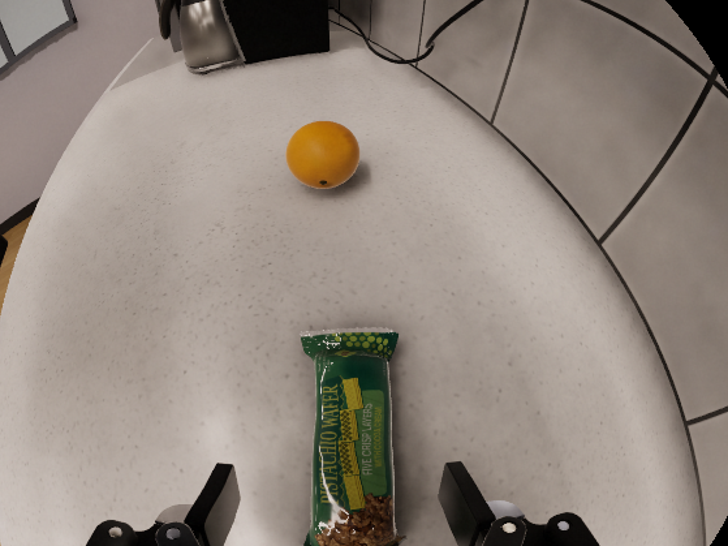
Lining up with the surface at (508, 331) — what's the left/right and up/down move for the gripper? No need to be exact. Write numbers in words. Right twelve centimetres; up four centimetres
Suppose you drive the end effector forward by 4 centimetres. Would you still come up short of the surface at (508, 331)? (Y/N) Y
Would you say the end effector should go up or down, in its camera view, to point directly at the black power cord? Up
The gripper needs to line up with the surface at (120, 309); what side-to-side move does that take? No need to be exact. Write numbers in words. Left seventeen centimetres
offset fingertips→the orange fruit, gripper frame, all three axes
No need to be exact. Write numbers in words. Left one centimetre; up sixteen centimetres; forward eleven centimetres
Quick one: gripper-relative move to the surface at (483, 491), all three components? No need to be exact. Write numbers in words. Right eight centimetres; down four centimetres; forward one centimetre
